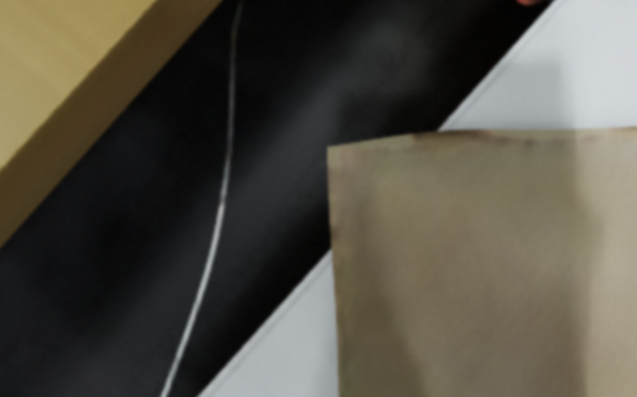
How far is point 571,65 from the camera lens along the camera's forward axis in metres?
0.198

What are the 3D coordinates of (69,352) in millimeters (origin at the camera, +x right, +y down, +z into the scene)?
(-302, 188, 925)

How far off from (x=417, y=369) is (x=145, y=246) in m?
0.799

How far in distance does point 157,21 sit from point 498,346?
0.435ft

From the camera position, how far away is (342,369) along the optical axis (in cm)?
18.5

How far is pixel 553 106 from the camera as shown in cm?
19.6

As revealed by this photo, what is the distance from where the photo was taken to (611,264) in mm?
184

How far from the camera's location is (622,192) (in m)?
0.187

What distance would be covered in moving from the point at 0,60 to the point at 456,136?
12.7 cm

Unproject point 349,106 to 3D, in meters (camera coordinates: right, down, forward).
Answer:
(0.042, -0.120, 0.961)

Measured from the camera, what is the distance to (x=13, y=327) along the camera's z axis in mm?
938

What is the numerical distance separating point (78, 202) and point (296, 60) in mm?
334

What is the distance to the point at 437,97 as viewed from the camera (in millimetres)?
952

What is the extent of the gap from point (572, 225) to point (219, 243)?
0.775m

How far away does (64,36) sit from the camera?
21.1 centimetres

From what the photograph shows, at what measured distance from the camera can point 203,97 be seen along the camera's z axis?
982 mm

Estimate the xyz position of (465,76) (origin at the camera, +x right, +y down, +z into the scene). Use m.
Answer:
(0.193, -0.159, 0.955)
